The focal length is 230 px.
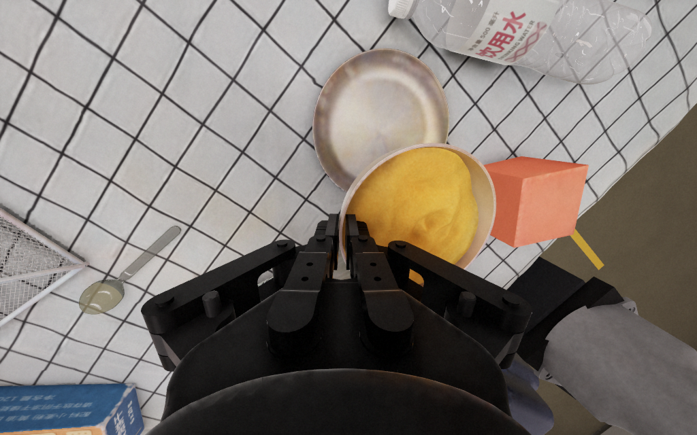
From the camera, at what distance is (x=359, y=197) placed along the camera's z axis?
0.505 feet

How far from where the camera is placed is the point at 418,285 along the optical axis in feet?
0.375

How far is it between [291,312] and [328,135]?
0.635 feet

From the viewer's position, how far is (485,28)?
172 mm

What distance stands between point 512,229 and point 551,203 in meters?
0.040

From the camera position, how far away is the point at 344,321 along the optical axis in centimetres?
6.9

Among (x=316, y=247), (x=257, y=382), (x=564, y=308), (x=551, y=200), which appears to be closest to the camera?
(x=257, y=382)

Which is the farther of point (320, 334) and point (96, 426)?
point (96, 426)

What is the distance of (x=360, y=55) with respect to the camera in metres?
0.196

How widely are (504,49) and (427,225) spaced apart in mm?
157

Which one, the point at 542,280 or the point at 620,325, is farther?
the point at 542,280

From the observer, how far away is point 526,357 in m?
0.365

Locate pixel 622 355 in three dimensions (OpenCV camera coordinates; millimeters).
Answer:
(353, 178, 296)

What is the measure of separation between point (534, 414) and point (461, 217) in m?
0.509

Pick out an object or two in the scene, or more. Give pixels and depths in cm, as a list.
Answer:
- orange red cube (529,211): 21.1 cm
- spoon (105,298): 24.3 cm
- wire mesh basket (48,242): 21.2 cm

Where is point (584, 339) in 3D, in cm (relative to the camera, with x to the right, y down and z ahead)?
(33.5, 17.3, 32.7)

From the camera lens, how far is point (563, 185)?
8.17 inches

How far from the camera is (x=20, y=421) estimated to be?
236mm
